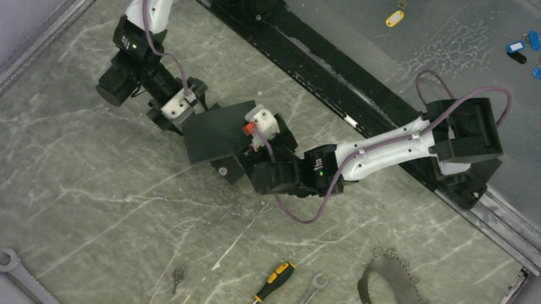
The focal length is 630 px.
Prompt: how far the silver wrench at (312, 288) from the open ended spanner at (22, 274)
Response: Around 0.60 metres.

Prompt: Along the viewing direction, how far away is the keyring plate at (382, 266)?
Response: Around 1.32 metres.

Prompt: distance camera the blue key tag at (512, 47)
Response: Around 1.44 metres.

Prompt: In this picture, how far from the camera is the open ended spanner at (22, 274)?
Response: Around 1.30 metres.

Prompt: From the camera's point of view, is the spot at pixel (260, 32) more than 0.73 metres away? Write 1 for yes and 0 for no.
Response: 1

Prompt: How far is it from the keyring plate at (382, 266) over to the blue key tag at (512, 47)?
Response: Around 0.58 metres.

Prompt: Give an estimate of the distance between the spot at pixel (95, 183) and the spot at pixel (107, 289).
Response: Around 0.22 metres.

